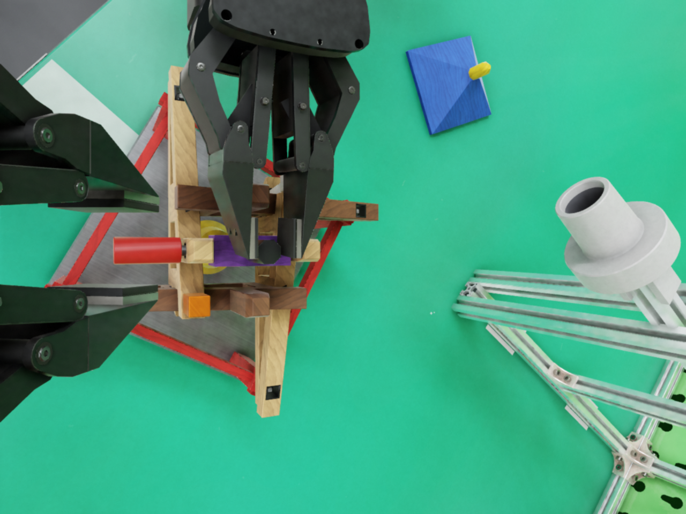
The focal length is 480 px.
Estimate how far from the lens the square pyramid at <454, 74> is.
=> It's roughly 20.8 inches from the lens.
Determine the additional camera distance of the point at <657, 371> over the brown rafter at <241, 304>.
=> Something like 18.7 inches.
I want the one farther from the camera, the peg at <201, 306> or the point at <247, 333>.
=> The farther one is the point at <247, 333>.
How far away from the viewer does the point at <14, 115> sit?
=> 4.0 inches from the camera.
Between the point at <401, 277> and the point at <237, 472>, what's closest to the camera?
=> It's the point at <237, 472>.
Length of the straight line joining the brown rafter at <241, 304> and the peg at <201, 306>?
=> roughly 1.0 inches
Say the depth of the point at <498, 154>.
=> It's 23.7 inches away.
